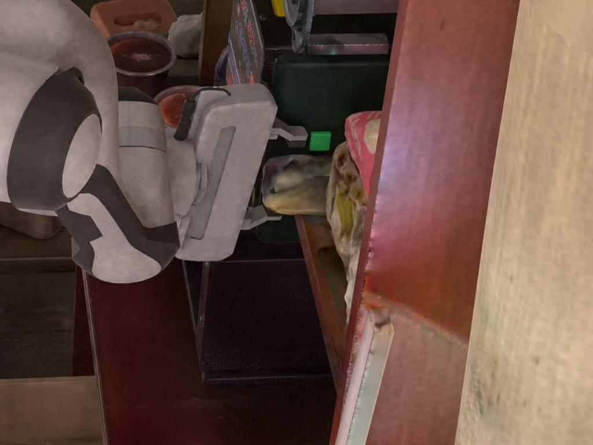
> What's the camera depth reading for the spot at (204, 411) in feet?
Depth: 8.0 feet.
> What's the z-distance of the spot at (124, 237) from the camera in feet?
6.6 feet, roughly.
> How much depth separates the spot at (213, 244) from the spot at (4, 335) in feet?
My estimate is 4.5 feet.
